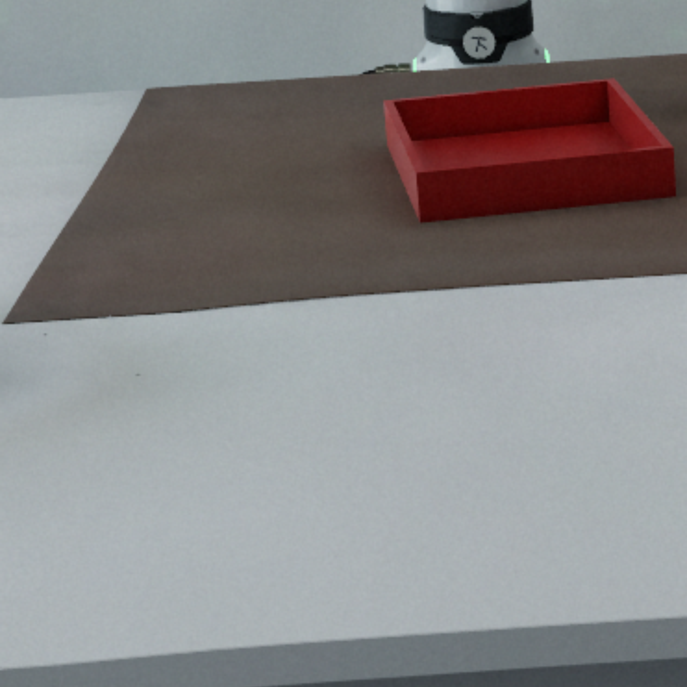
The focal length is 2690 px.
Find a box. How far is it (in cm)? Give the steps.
Pixel: (482, 145)
Edge pixels: (394, 162), (664, 135)
Span in the image = sqrt((664 - 394)**2 + (162 - 135)**2) = 271 px
Actual span ~ 23.8 cm
Distance = focal length * actual span / span in the image = 2690 * 23.8 / 271 = 236.2 cm
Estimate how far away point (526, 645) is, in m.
1.429
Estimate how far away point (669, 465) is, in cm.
164.2
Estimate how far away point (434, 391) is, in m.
1.802
